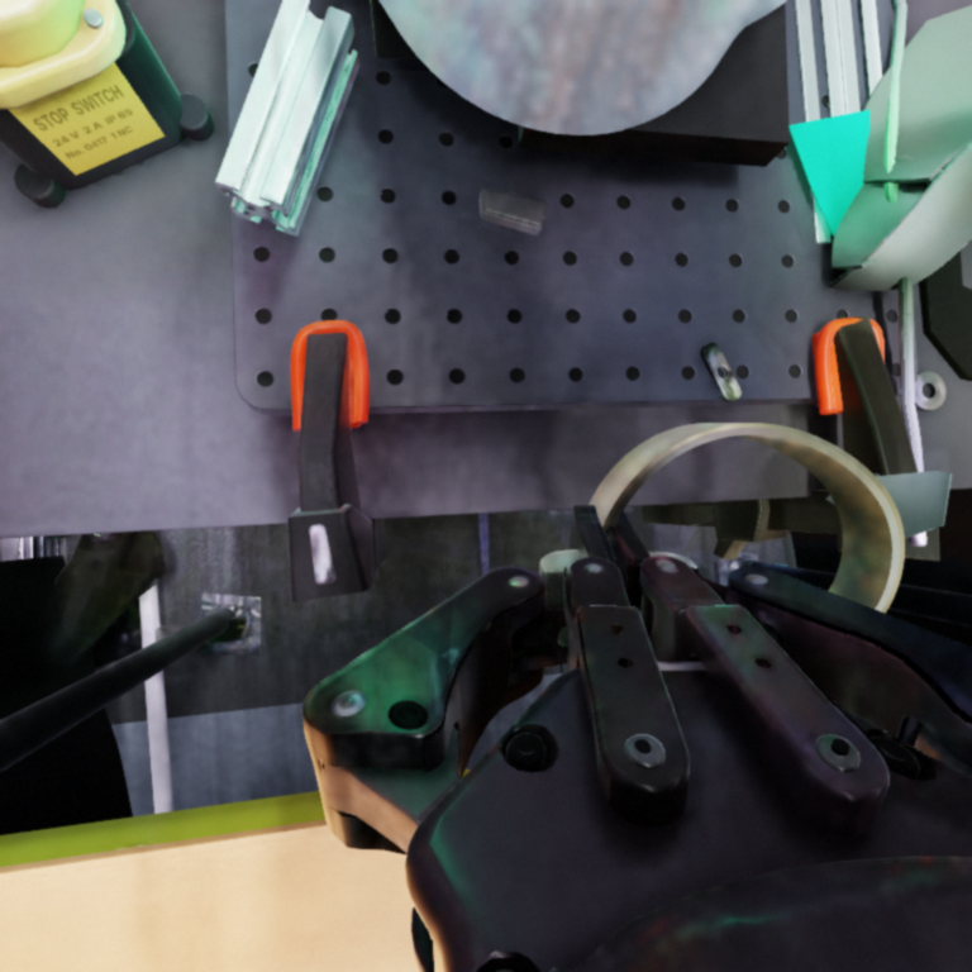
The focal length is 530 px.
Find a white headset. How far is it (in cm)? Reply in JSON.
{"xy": [938, 52], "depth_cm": 24.2}
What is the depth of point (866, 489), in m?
0.142
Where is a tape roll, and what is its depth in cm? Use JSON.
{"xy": [900, 510], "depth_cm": 16.0}
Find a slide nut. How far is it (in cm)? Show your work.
Pixel: (727, 391)
Edge pixels: (706, 344), (734, 401)
Span in the image = √((734 − 706)² + (401 − 344)²) = 64 px
Physical span ≈ 2.7 cm
Distance from the camera = focal length × physical span ÷ span in the image = 530 × 2.7 ÷ 64 = 22.4 cm
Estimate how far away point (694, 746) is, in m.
0.080
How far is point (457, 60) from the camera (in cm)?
18.1
